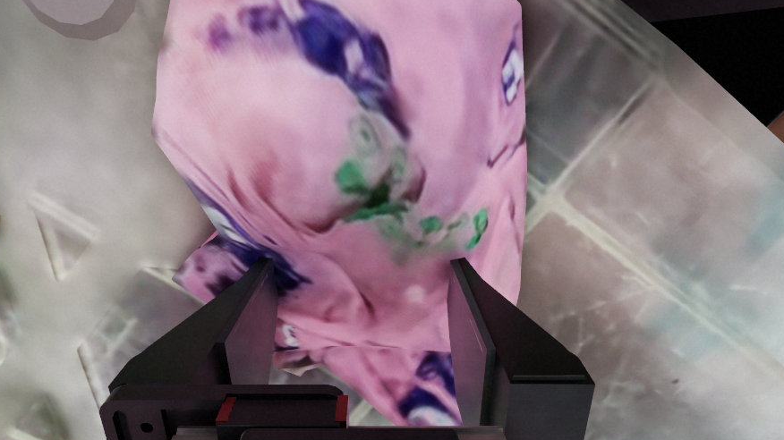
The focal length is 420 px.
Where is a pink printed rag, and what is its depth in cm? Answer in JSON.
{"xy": [344, 75], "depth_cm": 14.4}
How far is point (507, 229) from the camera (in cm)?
19.1
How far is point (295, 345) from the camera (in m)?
0.207
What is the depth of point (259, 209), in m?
0.160
